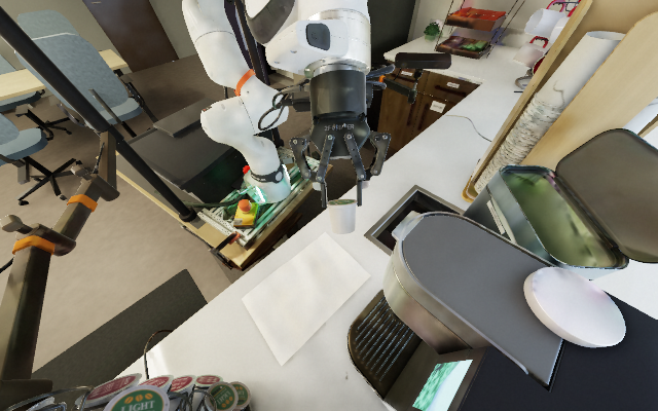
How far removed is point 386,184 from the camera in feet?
2.473

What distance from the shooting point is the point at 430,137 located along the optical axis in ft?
3.005

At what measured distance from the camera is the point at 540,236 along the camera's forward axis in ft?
1.545

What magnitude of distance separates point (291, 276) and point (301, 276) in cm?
2.7

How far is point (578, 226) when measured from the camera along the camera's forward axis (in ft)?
1.305

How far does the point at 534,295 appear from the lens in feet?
0.633

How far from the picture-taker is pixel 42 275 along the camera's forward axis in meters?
0.268

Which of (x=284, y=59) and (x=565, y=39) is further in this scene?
(x=565, y=39)

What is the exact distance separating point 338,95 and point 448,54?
0.636 meters

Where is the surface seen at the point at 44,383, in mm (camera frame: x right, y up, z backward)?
(-287, -180, -212)

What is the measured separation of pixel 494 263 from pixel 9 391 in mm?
474

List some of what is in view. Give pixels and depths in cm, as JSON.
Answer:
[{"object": "black pod rack", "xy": [82, 403], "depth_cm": 18.3}, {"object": "white paper sheet", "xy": [306, 302], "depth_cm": 51.1}]

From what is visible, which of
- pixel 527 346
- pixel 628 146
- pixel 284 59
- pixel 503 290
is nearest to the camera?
pixel 527 346

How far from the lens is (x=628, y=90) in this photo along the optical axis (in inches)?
14.20

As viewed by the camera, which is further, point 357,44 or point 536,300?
point 357,44

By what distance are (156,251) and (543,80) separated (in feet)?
7.393

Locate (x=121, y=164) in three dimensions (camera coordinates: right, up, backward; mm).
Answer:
(-1113, 218, -1130)

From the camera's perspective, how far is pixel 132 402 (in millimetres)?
196
